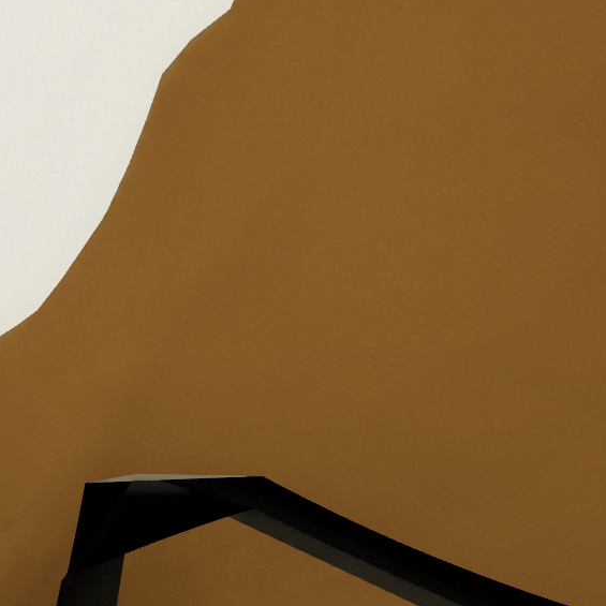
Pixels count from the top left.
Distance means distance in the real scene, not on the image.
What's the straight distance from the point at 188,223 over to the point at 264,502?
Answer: 11.2 cm
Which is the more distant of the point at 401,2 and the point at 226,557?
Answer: The point at 401,2
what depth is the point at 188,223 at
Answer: 12.9 cm
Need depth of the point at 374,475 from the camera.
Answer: 10.6 cm
